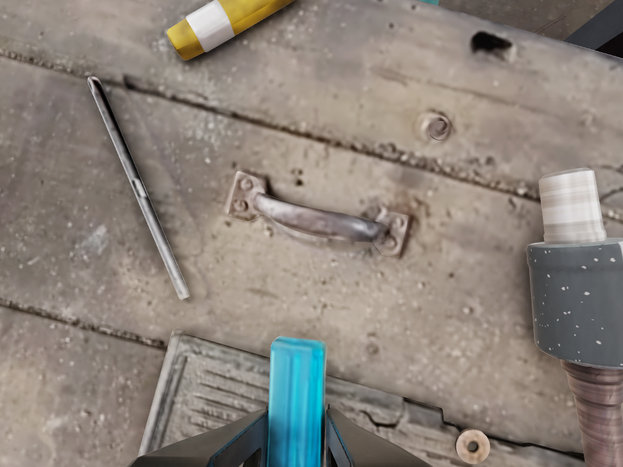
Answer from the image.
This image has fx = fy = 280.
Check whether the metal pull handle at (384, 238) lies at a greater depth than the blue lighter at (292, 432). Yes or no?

Yes.

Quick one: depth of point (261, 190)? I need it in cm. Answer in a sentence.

The depth of point (261, 190) is 15.5 centimeters.

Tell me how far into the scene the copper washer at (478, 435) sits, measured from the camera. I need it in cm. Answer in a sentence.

The copper washer at (478, 435) appears at a camera distance of 14.9 centimeters.

